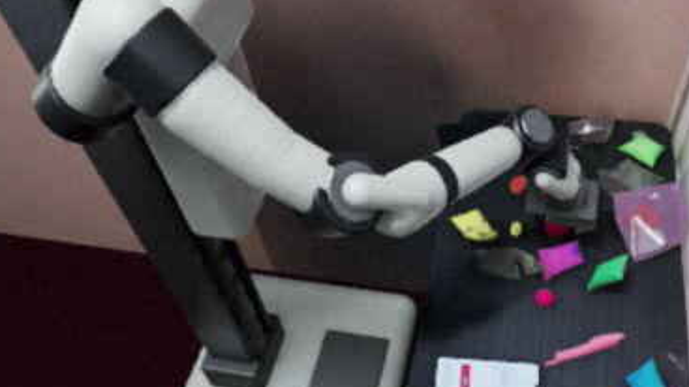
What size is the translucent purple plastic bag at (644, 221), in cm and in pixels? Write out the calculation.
Real size ≈ 10.3 cm
Opposite edges: (619, 229), (686, 209)
Apparent size = √((686 - 619)² + (229 - 209)²) = 70 px
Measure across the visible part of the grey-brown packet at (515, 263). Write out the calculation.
Real size ≈ 11.0 cm
Opposite edges: (469, 263), (542, 263)
Apparent size = 542 - 469 = 73 px
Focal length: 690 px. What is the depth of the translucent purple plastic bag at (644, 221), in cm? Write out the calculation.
Depth = focal length · real size / apparent size = 690 · 10.3 / 70 = 101.5 cm
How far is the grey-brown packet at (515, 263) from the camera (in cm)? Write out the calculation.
Depth = focal length · real size / apparent size = 690 · 11.0 / 73 = 104.0 cm
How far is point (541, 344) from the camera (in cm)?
98.6
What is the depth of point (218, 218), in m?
0.99
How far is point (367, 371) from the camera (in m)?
1.51
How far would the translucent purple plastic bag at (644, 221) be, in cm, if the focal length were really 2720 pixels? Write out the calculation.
Depth = focal length · real size / apparent size = 2720 · 10.3 / 70 = 400.2 cm
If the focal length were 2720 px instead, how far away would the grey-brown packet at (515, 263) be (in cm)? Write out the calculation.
Depth = focal length · real size / apparent size = 2720 · 11.0 / 73 = 409.9 cm
